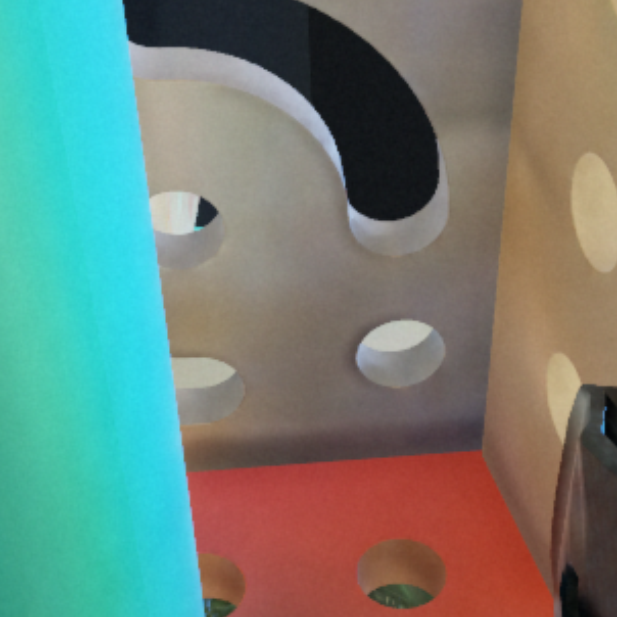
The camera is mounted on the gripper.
What is the depth value of point (195,70)? A rough figure will do.
=> Depth: 19 centimeters.
What is the depth value of point (430,346)? A rough figure will do.
=> Depth: 23 centimeters.
What is the depth value of point (291,583)? A rough figure will do.
=> Depth: 22 centimeters.
What is the depth value of point (528,74)? A rough figure will do.
=> Depth: 19 centimeters.
What is the depth value of point (315,462)? A rough figure will do.
=> Depth: 24 centimeters.
What is the depth value of point (362,293)? A rough figure will do.
=> Depth: 22 centimeters.
